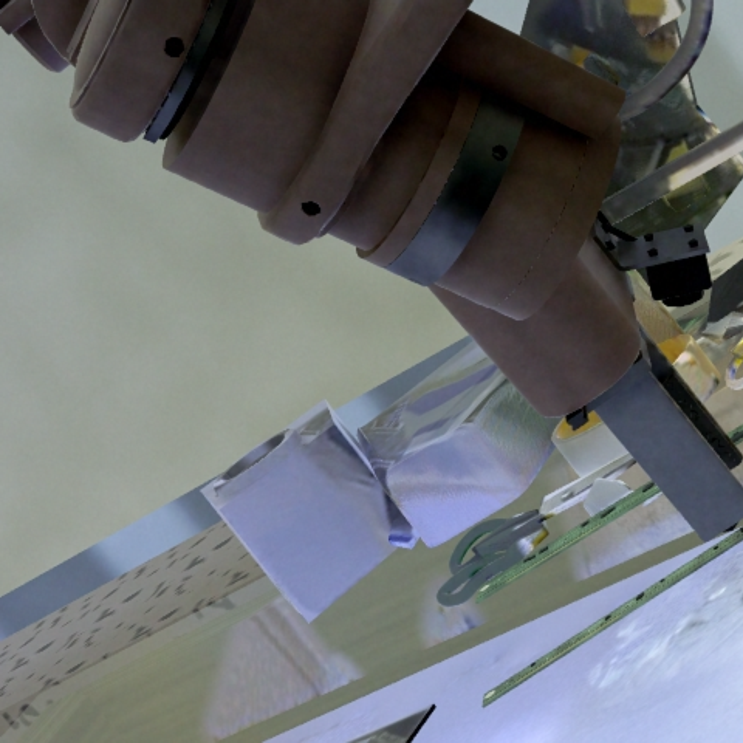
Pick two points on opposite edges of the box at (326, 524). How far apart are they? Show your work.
Actual size: about 9.4 cm
Opposite edges: (261, 442), (365, 574)
Apparent size = sqrt((365 - 261)^2 + (574 - 442)^2) = 168 px
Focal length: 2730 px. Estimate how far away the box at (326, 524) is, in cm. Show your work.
Depth = focal length * actual size / apparent size = 2730 * 9.4 / 168 = 152.8 cm
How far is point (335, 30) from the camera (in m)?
0.71
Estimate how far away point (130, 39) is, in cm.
70.2
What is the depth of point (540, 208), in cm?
73.1
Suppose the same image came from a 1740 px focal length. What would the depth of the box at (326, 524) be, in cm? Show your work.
Depth = focal length * actual size / apparent size = 1740 * 9.4 / 168 = 97.4 cm
